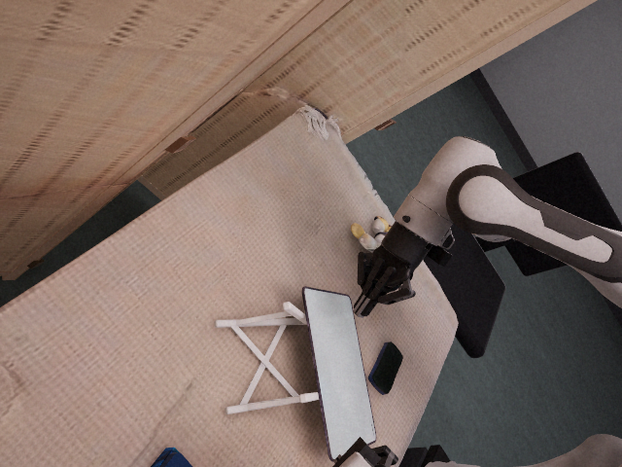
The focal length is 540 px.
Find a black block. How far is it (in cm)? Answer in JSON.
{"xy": [386, 367], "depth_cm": 115.0}
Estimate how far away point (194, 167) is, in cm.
162.0
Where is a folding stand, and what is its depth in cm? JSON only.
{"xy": [293, 398], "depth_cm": 88.3}
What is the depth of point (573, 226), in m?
0.713
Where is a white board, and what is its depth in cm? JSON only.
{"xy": [344, 409], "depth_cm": 98.9}
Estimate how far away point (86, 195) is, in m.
0.992
